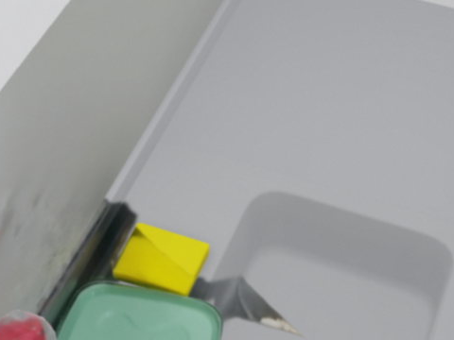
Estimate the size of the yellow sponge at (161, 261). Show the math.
Physical span ≈ 11.0 cm
Edge pixels: (122, 249), (199, 273)
Span in pixels = sqrt((199 - 122)^2 + (273 - 249)^2) = 81 px
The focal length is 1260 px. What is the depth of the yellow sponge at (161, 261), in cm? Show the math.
Depth = focal length * physical span / span in pixels = 1260 * 11.0 / 81 = 171.1 cm
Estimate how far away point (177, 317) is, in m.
1.652
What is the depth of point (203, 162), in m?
1.874
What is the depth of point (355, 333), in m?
1.810
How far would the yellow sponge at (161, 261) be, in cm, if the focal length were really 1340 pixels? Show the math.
Depth = focal length * physical span / span in pixels = 1340 * 11.0 / 81 = 182.0 cm
